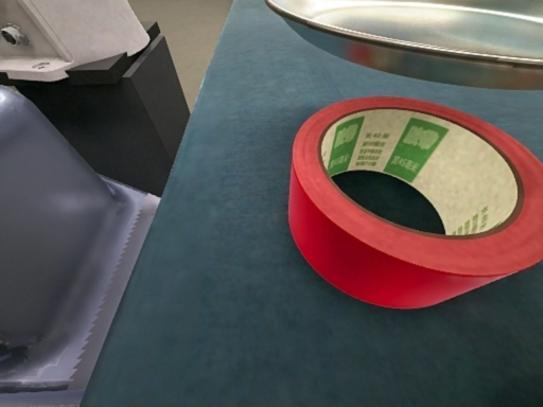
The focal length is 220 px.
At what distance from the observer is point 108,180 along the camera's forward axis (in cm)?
33.1

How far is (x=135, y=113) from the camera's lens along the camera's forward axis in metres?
0.29

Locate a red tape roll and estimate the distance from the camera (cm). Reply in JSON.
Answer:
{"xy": [485, 208], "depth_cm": 9.7}

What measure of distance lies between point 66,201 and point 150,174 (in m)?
0.15

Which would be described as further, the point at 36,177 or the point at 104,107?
the point at 104,107

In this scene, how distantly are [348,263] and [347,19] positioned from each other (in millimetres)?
111

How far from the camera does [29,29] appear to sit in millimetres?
220

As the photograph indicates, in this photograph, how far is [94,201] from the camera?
0.901 ft

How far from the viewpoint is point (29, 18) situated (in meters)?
0.21

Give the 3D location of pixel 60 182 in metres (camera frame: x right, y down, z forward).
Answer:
(-0.218, -0.021, 0.231)

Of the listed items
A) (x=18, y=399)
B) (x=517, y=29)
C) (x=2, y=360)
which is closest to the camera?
(x=517, y=29)

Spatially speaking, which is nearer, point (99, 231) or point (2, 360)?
point (2, 360)

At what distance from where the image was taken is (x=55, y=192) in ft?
0.74

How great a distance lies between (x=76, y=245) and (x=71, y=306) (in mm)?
64

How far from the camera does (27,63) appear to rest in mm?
240

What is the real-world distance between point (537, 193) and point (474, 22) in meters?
0.08

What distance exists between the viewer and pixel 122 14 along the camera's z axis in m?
0.26

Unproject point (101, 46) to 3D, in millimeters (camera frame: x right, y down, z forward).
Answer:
(-188, -174, 246)
